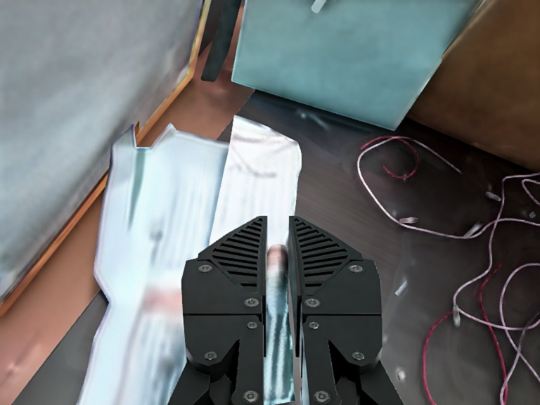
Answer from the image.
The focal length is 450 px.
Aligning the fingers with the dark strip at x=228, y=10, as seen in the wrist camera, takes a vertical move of 11 centimetres up.
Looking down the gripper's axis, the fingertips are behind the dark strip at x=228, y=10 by 17 centimetres.
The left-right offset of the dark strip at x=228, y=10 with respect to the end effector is 3 centimetres to the left.
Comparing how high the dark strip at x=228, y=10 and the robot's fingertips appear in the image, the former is higher.
